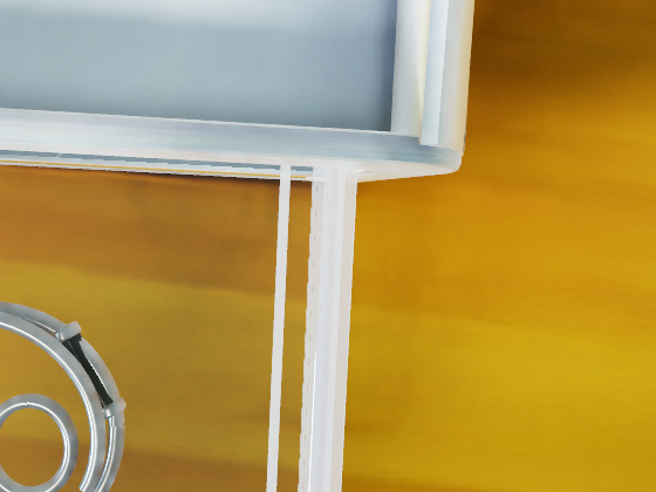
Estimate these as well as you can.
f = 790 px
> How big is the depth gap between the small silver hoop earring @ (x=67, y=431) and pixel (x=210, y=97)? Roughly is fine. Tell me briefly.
Looks like 6 centimeters.
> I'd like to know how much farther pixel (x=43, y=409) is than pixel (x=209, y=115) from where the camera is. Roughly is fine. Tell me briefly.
It's 6 centimeters deeper.
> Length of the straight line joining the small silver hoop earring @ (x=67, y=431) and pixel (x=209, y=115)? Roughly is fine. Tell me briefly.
I get 9 centimeters.
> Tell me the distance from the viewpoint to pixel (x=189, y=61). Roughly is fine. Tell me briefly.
About 9 centimeters.
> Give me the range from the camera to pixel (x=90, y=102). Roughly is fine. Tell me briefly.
9 centimeters, roughly.
